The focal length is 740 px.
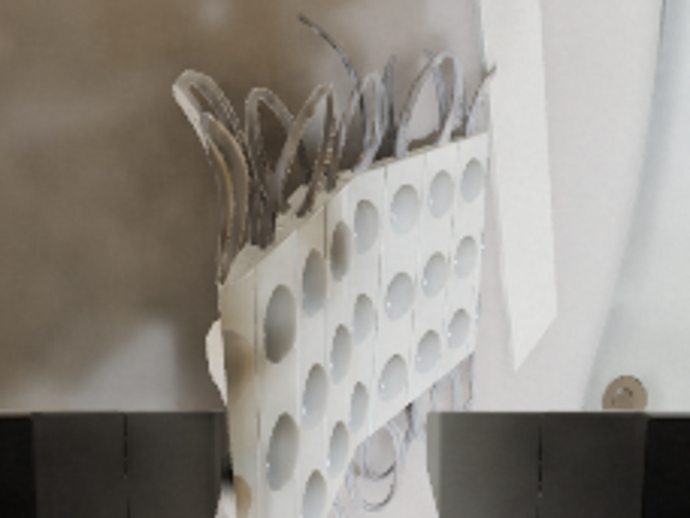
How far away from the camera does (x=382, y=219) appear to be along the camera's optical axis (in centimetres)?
19.5

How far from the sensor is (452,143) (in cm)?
21.9

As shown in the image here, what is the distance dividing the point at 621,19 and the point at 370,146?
19.1 centimetres

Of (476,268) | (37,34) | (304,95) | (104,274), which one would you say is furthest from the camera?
(476,268)

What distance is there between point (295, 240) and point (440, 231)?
0.093m

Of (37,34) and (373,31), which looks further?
(373,31)

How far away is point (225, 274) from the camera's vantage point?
0.111 m

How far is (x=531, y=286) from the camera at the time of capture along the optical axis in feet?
0.963

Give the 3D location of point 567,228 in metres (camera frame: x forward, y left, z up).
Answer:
(0.319, -0.094, 0.013)

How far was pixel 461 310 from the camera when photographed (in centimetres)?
24.5

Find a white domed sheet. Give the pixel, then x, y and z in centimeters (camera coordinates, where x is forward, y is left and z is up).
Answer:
(364, 307), at (18.9, -0.5, -1.2)

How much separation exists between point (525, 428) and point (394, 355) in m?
0.127

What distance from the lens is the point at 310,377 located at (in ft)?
0.497

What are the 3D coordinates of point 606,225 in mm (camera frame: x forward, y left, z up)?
(357, -124, 16)

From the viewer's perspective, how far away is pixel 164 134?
143 mm

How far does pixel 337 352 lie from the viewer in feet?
0.553

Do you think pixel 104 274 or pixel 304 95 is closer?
pixel 104 274

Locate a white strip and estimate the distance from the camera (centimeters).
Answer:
(534, 295), 29.8 centimeters

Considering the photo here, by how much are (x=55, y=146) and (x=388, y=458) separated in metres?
0.155
